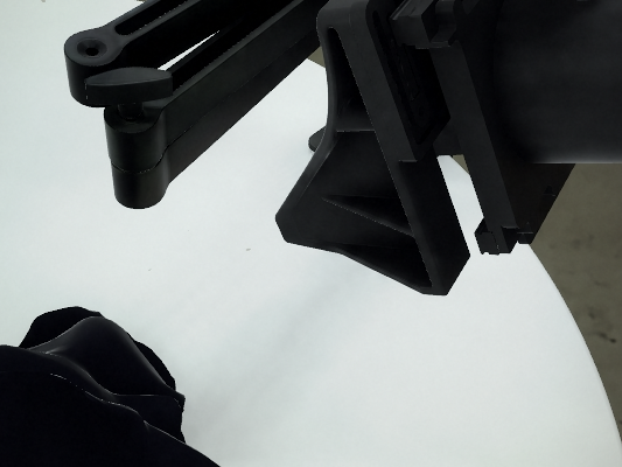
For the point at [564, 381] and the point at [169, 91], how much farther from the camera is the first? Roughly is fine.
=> Roughly 19 centimetres.
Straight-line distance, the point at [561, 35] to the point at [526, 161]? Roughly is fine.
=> Roughly 5 centimetres.
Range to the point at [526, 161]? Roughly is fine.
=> Roughly 33 centimetres.
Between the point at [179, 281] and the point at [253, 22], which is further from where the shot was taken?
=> The point at [179, 281].
